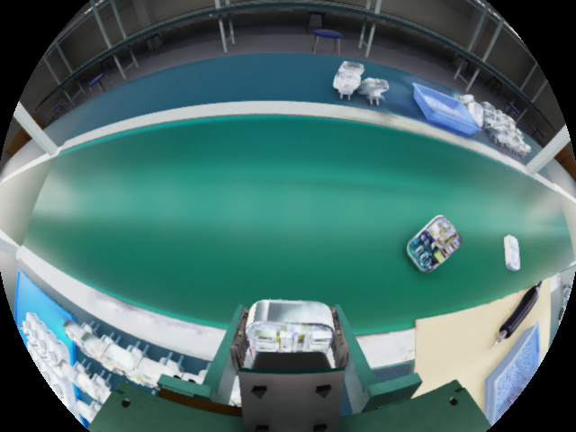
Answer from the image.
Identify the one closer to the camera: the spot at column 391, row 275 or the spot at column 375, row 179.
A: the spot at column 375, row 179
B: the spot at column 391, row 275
B: the spot at column 391, row 275
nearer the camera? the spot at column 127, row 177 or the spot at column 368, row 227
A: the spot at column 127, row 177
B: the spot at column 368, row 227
B: the spot at column 368, row 227
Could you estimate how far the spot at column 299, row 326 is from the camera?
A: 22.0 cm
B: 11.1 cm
B: 11.1 cm
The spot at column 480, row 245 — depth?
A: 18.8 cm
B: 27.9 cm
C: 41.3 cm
B: 27.9 cm
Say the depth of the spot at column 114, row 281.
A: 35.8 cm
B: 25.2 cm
B: 25.2 cm
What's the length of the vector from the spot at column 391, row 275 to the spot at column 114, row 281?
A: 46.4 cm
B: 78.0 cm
A: 46.4 cm
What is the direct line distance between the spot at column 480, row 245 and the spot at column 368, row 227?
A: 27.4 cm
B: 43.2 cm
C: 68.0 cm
A: 27.4 cm
